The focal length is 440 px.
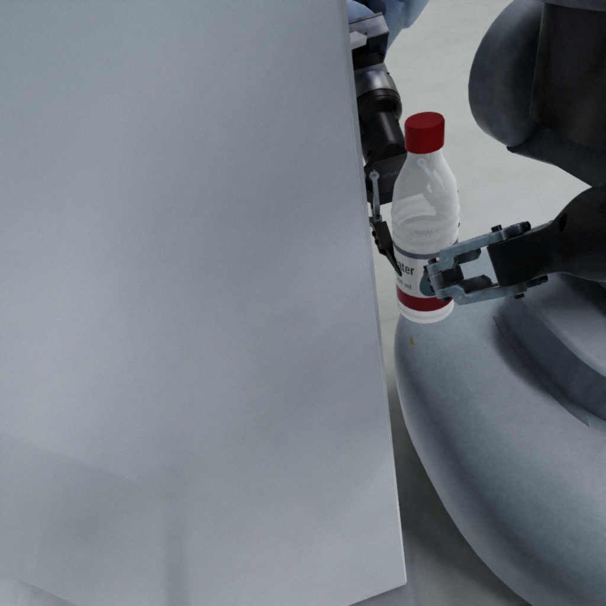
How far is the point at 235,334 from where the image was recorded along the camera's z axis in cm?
23.0

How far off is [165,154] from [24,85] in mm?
46

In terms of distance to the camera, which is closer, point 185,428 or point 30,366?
point 30,366

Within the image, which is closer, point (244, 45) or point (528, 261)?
point (244, 45)

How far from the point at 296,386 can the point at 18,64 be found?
0.204 m

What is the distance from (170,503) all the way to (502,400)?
0.400 meters

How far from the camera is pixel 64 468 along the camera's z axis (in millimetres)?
264

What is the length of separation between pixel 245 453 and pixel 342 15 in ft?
0.860

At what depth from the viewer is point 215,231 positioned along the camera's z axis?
18.8 centimetres

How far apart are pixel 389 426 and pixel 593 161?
0.922ft

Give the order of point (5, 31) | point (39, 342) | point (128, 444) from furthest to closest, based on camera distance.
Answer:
point (128, 444)
point (39, 342)
point (5, 31)

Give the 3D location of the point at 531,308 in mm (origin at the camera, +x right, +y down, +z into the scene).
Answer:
(278, 6, 530)

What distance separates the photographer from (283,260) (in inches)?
8.15

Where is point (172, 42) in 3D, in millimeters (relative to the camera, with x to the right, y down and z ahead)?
(-42, -84, 141)

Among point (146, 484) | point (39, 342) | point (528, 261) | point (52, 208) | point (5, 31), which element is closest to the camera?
point (5, 31)

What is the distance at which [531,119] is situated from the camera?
1.370 ft

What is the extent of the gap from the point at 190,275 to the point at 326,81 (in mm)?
99

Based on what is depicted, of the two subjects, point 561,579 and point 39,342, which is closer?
point 39,342

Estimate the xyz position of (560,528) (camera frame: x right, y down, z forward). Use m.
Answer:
(0.258, 0.226, 0.436)

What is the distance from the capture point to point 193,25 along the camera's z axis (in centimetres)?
13.9

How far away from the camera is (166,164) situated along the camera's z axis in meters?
0.165

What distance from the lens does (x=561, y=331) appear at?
495 millimetres

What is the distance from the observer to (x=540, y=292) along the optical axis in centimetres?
54.1
